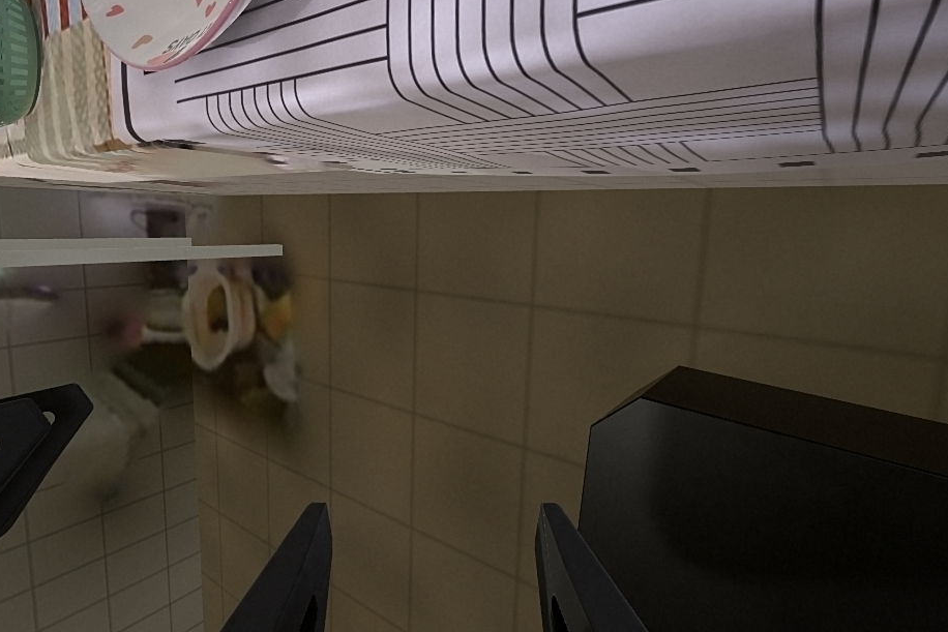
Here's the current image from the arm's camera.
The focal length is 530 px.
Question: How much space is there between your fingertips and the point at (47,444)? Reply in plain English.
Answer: Straight-line range from the fingertips to the point at (47,444): 223 mm.

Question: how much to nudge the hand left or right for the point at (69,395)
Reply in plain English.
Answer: Lining my fingers up with the point at (69,395) takes a sideways move of 166 mm left.

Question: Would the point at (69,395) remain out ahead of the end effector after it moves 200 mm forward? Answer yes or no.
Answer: No.

